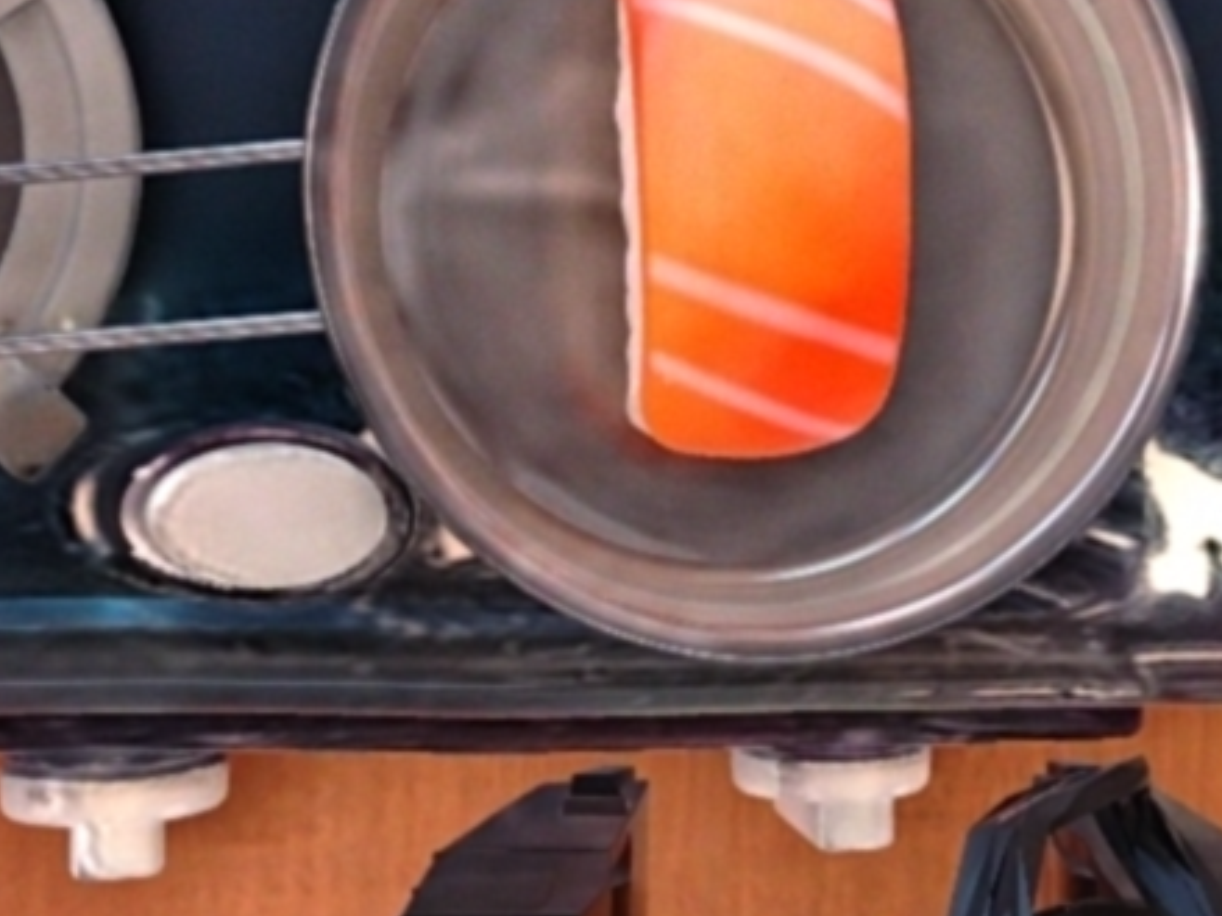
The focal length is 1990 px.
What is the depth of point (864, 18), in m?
0.21
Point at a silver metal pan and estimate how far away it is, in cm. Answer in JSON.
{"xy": [427, 140], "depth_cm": 22.4}
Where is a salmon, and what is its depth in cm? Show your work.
Pixel: (805, 352)
Edges: (624, 187), (909, 187)
Apparent size = 909 - 624 = 285 px
Real size ≈ 3.2 cm
Distance from the camera = focal length * real size / apparent size = 1990 * 3.2 / 285 = 22.3 cm
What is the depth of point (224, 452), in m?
0.22
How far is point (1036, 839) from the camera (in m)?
0.09
